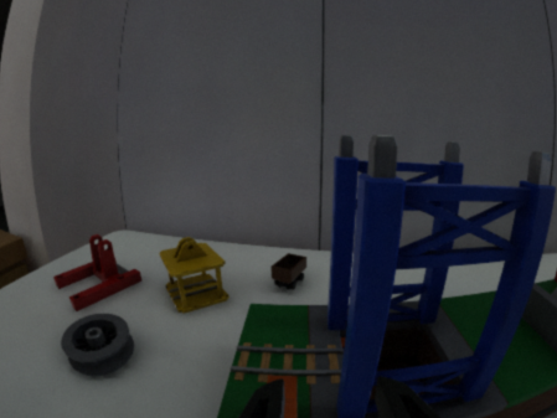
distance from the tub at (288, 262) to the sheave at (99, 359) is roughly 24.3 cm
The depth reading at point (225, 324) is 25.9 cm.
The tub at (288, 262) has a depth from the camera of 35.0 cm.
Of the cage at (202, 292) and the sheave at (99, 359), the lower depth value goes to the sheave.
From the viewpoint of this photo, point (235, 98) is 41.1 cm away.
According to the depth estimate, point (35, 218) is 79.2 cm from the camera.
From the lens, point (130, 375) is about 18.1 cm away.
